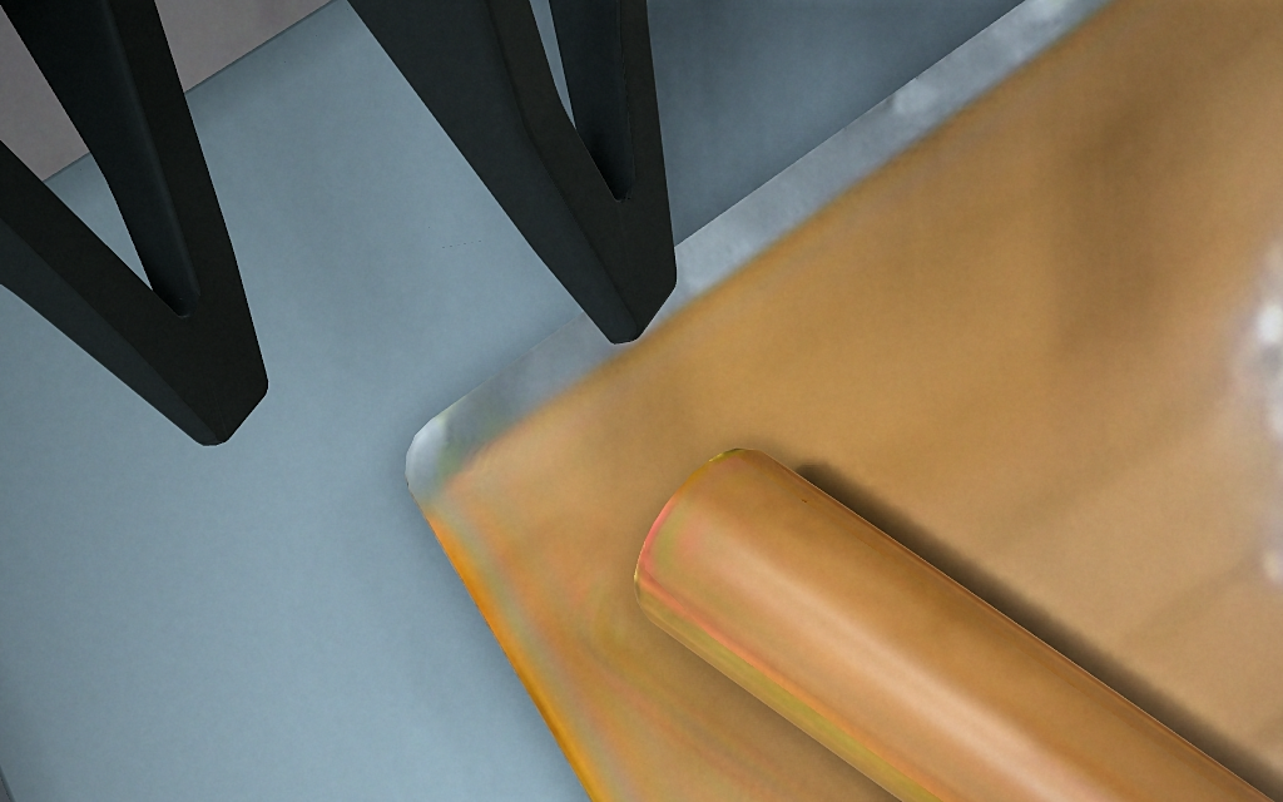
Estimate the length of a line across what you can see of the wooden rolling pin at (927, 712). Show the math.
Physical size ~ 2.7 cm
Edges: (878, 785), (998, 611)
Size in pixels = sqrt((998 - 878)**2 + (785 - 611)**2) = 211 px
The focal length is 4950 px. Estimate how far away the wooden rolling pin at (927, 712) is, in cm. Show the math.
Distance from the camera = focal length * physical size / size in pixels = 4950 * 2.7 / 211 = 63.3 cm
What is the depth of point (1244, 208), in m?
0.65
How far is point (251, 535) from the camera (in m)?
0.71
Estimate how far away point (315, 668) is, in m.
0.70
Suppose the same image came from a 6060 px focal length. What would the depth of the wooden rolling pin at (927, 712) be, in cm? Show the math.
Distance from the camera = focal length * physical size / size in pixels = 6060 * 2.7 / 211 = 77.5 cm
